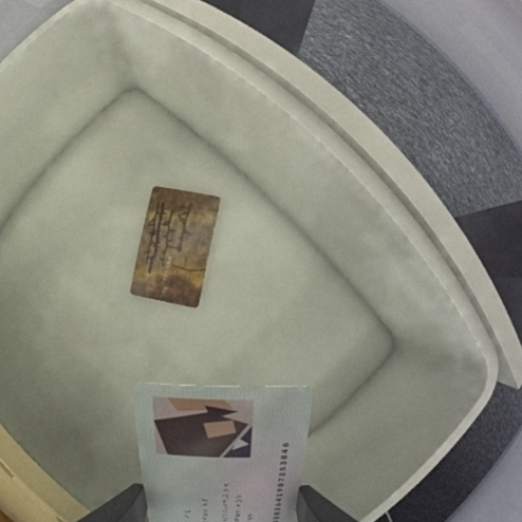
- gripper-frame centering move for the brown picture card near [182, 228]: 3 cm left; 12 cm up
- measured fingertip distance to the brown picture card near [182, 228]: 18 cm
